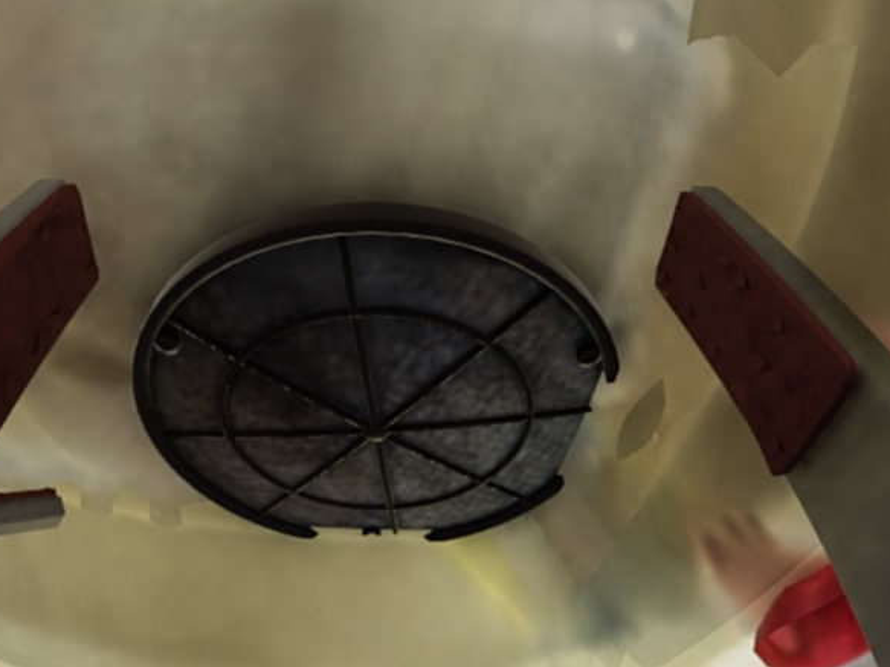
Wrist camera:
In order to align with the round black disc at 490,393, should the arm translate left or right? right
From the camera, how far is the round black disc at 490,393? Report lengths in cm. approx. 17.5 centimetres
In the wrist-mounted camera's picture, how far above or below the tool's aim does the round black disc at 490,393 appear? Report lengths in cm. down: 9.3 centimetres
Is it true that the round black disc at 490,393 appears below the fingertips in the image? yes
